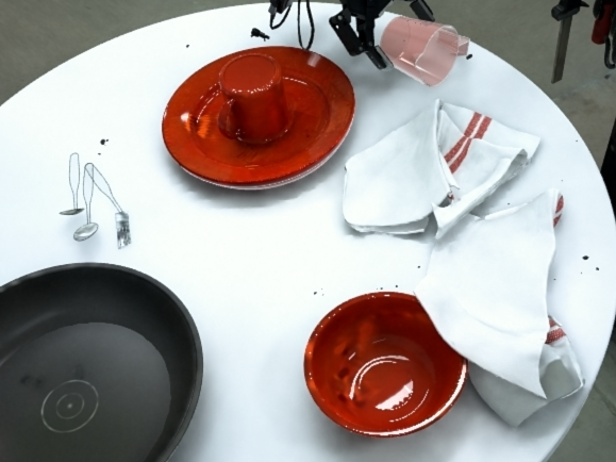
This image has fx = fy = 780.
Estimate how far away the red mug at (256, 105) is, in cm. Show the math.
Real size ≈ 11.4 cm
Opposite edges: (256, 53), (256, 144)
Size in pixels = 144 − 53 = 91 px
Distance = focal length × real size ÷ size in pixels = 780 × 11.4 ÷ 91 = 97.7 cm
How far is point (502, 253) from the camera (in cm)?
88.5
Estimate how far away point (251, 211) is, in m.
0.983
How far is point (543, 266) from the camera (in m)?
0.852
